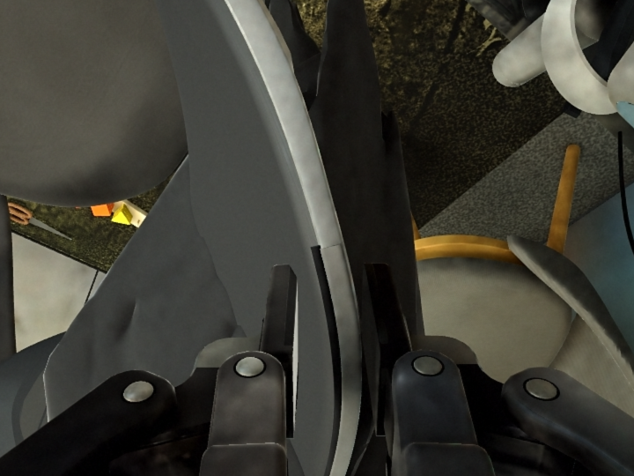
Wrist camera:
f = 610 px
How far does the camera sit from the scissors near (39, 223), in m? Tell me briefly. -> It's 1.71 meters away.
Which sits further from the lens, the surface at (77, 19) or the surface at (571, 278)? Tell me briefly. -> The surface at (571, 278) is farther.
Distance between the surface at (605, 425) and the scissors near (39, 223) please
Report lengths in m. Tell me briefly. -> About 1.81 meters.
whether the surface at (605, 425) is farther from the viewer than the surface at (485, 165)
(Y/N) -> N
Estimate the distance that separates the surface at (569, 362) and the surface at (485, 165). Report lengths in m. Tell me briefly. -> I get 0.51 meters.
